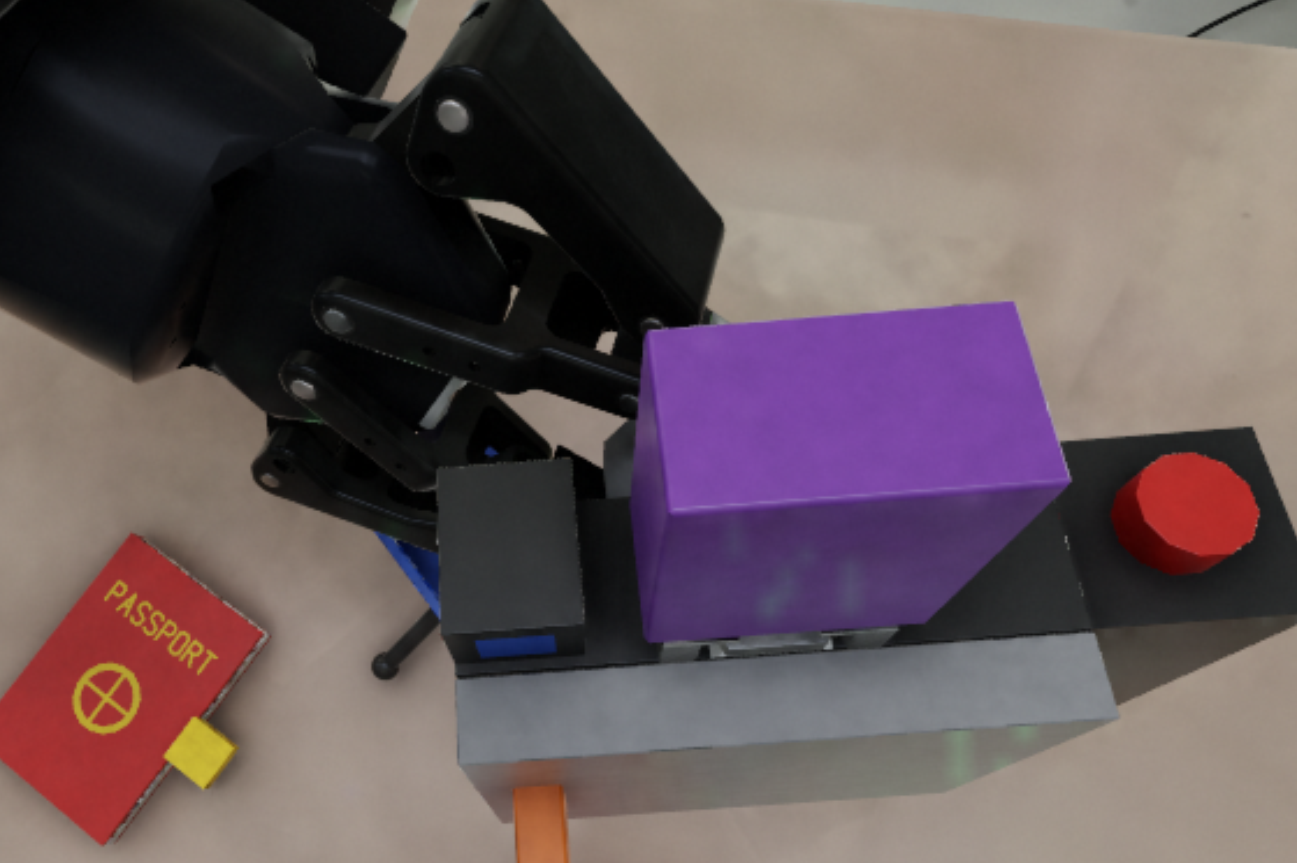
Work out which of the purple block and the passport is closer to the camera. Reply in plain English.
the purple block

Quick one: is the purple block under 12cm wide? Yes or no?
Yes

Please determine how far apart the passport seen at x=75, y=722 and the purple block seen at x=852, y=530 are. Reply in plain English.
roughly 44.4cm

